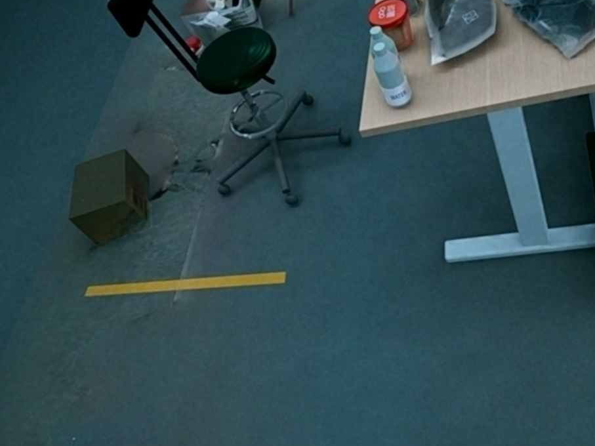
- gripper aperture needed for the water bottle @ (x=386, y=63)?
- 0.06 m
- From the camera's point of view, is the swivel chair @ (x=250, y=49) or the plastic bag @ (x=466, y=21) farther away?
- the swivel chair
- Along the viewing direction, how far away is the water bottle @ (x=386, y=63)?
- 1.54 m
